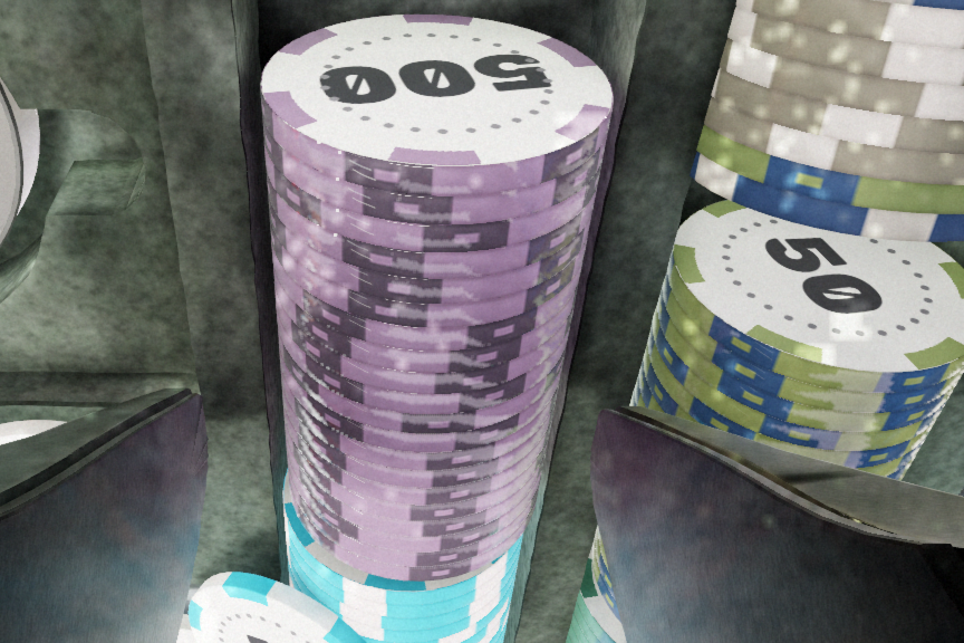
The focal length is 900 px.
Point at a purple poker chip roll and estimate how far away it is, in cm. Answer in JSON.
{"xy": [442, 103], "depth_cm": 9.6}
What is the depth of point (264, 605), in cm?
14.0
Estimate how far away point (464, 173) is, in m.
0.086
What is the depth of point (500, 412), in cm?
10.9
